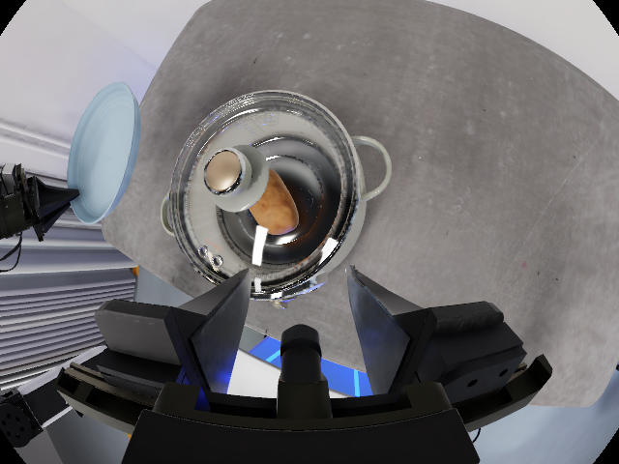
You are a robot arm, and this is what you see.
Taking depth into account, what's the distance between the clear glass lid at (x=238, y=168) and the blue plate at (x=116, y=152)? 20.3cm.
Taking depth into account, what's the distance between point (x=397, y=181) and point (x=249, y=293)? 31.0cm.
Taking depth into account, what's the distance between point (x=32, y=271) and point (x=567, y=304)? 181.5cm.
Taking depth into account, what's the distance between point (x=112, y=254) and point (x=87, y=265)? 23.4cm.
Less than 48cm between the lens and the clear glass lid at (x=238, y=168)? Return a boolean. True
Find the distance between the blue plate at (x=116, y=152) and the camera. 25.3cm.
Depth of point (x=249, y=293) from the viewer? 12.4cm.
Which is the more faraway one, point (x=32, y=271) or point (x=397, y=181)? Point (x=32, y=271).
